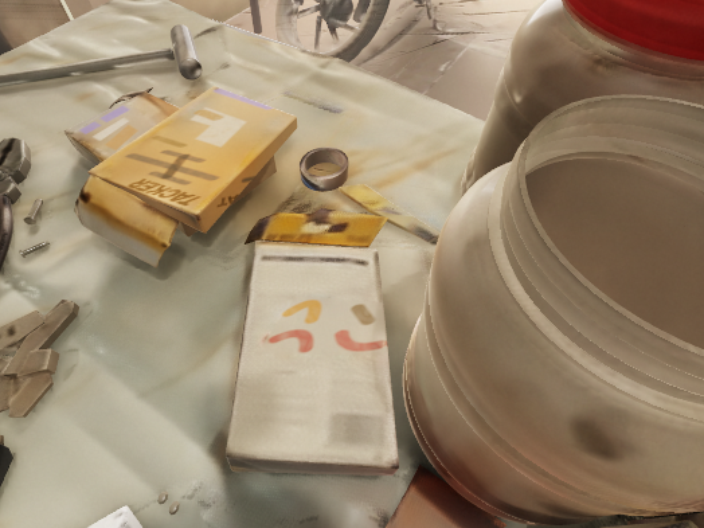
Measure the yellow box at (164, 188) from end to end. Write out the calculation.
Physical size ≈ 20.9 cm
Edges: (98, 235), (279, 110)
Size in pixels = √((279 - 98)² + (235 - 110)²) = 220 px
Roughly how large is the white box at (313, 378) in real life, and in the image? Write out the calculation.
Physical size ≈ 20.6 cm
Edges: (311, 474), (318, 209)
Size in pixels = √((318 - 311)² + (474 - 209)²) = 265 px
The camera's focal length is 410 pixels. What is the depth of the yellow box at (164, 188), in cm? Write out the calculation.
Depth = focal length · physical size / size in pixels = 410 · 20.9 / 220 = 39.0 cm
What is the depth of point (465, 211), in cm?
18.1
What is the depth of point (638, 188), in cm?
21.0
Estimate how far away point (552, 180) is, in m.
0.223
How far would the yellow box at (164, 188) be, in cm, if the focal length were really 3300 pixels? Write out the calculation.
Depth = focal length · physical size / size in pixels = 3300 · 20.9 / 220 = 313.5 cm
